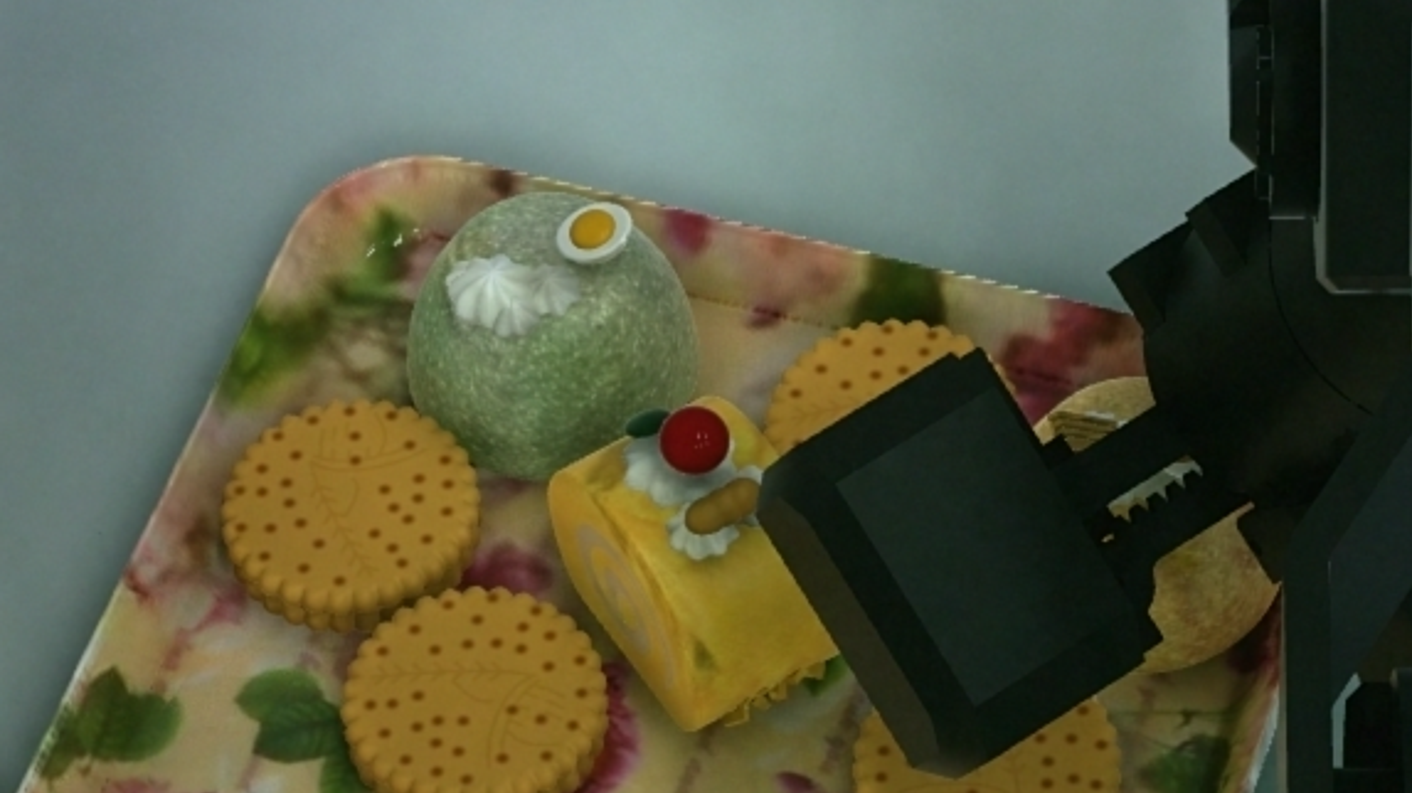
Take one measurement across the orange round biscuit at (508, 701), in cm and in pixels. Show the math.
Physical size ≈ 4.8 cm
Opposite edges: (345, 731), (606, 684)
Size in the image = √((606 − 345)² + (731 − 684)²) = 265 px
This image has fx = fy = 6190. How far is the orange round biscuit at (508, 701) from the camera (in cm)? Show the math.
Distance = focal length × physical size ÷ size in the image = 6190 × 4.8 ÷ 265 = 112.1 cm
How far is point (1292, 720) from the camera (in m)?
0.671
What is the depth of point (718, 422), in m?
1.116
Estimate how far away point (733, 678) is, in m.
1.126
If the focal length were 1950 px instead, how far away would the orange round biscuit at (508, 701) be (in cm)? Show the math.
Distance = focal length × physical size ÷ size in the image = 1950 × 4.8 ÷ 265 = 35.3 cm
